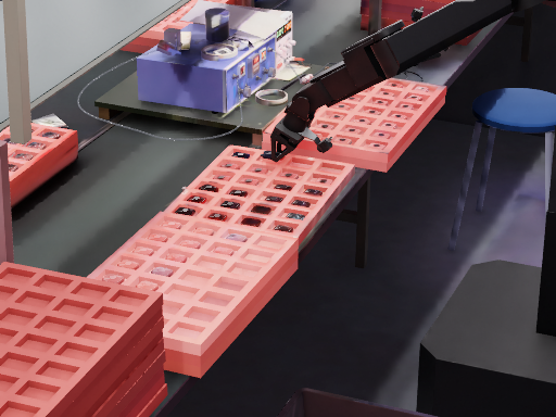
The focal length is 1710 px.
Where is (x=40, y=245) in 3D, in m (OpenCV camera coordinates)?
(-0.525, 0.083, 3.786)

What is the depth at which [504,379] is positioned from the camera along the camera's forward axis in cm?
429.0

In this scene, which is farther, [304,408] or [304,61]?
[304,61]

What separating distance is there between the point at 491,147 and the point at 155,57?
158.5 centimetres

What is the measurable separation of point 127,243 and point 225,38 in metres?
1.02

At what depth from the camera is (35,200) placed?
4.00 meters

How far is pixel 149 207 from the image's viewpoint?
13.034 ft

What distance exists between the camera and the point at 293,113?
406.6 cm

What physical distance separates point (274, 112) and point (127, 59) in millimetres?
662

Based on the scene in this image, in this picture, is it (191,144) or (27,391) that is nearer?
(27,391)

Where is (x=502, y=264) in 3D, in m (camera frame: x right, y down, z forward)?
(0.632, 0.158, 4.822)

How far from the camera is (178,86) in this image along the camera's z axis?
14.307 ft

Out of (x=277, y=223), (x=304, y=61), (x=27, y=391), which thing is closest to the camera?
(x=27, y=391)

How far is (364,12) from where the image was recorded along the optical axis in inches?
200.50

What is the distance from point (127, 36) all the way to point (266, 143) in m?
0.69

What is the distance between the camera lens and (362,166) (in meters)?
4.19

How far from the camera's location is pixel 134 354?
3.05 meters
